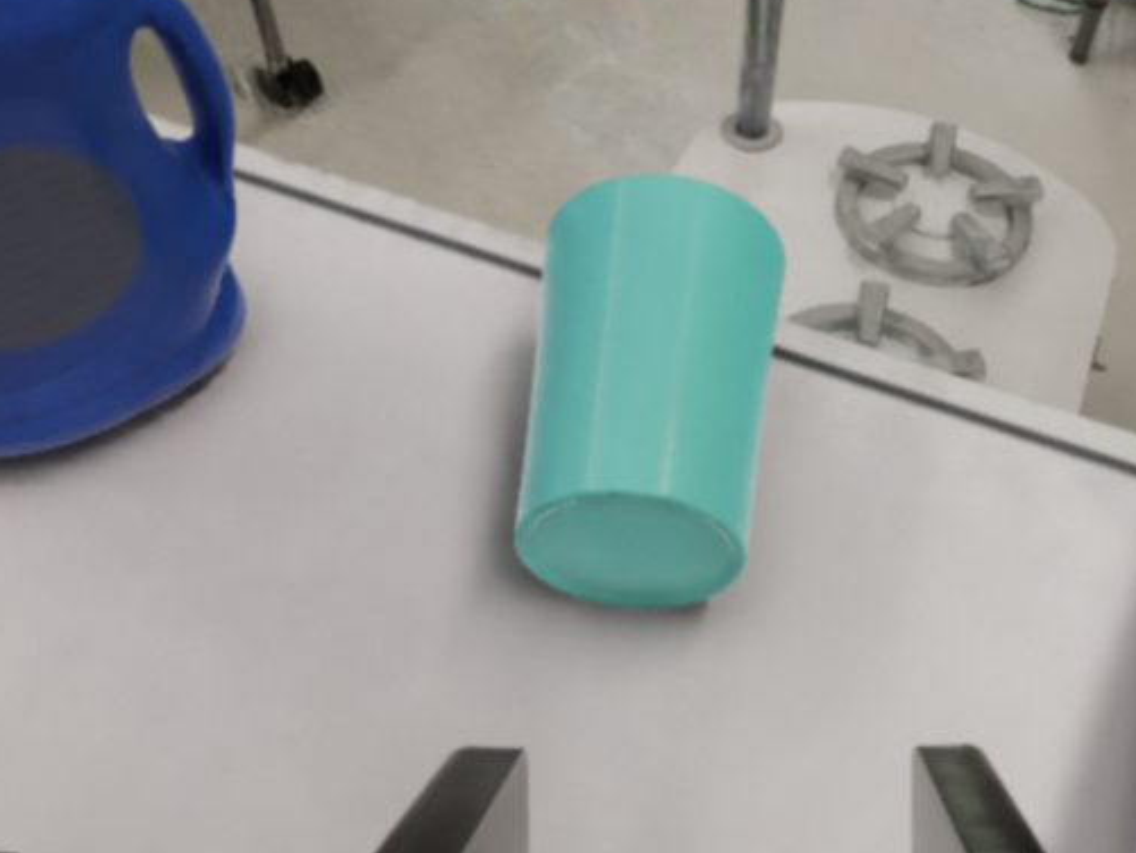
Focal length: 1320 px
How far does the teal cup lie from the point of view of this shot? Tell me briefly. Its depth is about 21.1 cm.
I'm curious how long the teal cup is. Tell me briefly. Somewhere around 8.0 cm.
Would you mind estimating how wide the teal cup is? Tell me briefly. 4.1 cm
